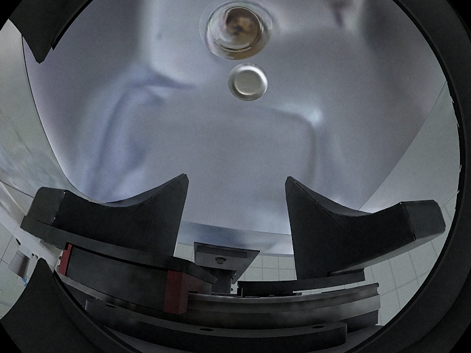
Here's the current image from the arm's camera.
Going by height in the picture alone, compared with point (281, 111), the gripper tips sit lower.
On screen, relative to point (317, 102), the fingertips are lower.
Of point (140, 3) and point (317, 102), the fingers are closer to point (317, 102).
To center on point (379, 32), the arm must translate right.
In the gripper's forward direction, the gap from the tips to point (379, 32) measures 140 millimeters.
